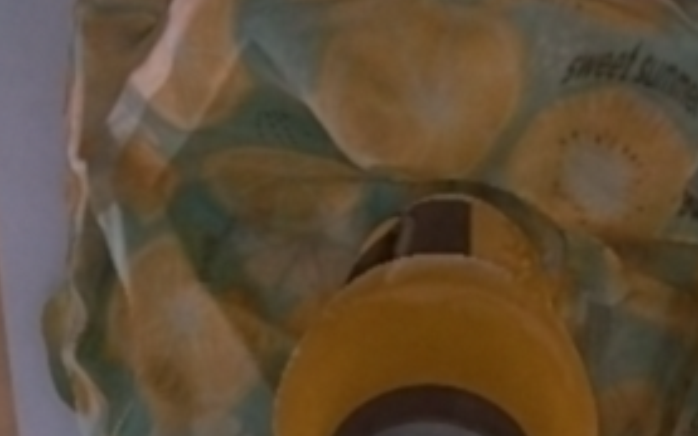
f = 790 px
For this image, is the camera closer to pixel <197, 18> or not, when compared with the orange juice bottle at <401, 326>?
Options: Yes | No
No
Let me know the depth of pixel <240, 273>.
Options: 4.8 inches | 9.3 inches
9.3 inches
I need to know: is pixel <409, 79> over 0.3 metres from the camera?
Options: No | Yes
No
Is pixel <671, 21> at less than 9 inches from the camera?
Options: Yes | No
Yes
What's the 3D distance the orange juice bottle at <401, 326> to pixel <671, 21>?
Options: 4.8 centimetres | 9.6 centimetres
9.6 centimetres
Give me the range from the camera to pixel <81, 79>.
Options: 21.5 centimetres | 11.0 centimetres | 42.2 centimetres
21.5 centimetres
